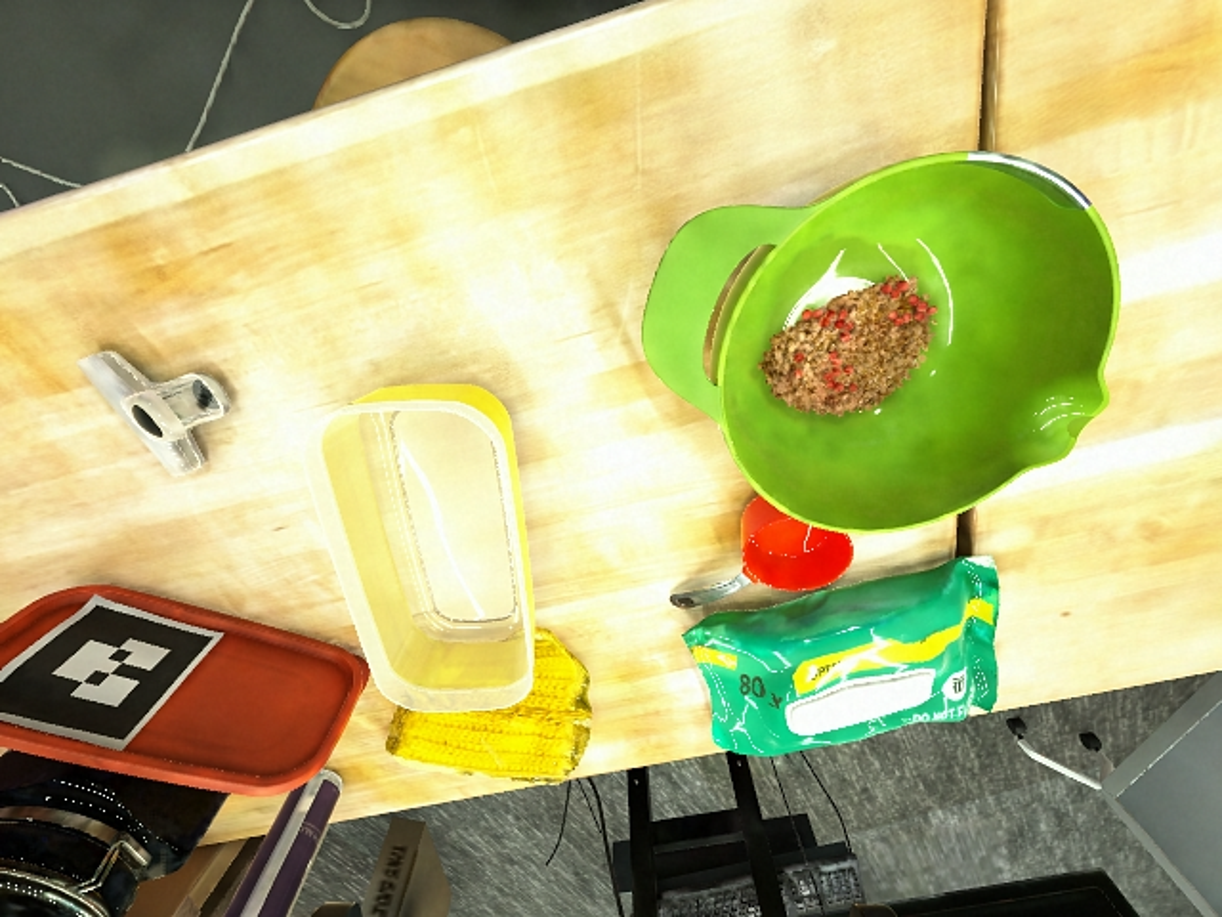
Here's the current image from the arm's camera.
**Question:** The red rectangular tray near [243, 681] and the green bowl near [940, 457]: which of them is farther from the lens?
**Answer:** Probably the red rectangular tray.

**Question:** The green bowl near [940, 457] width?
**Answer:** Just about 20.4 centimeters.

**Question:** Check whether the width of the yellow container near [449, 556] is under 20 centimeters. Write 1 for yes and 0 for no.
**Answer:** 1

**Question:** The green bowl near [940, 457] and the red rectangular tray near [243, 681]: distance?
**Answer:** Looks like 52.2 centimeters.

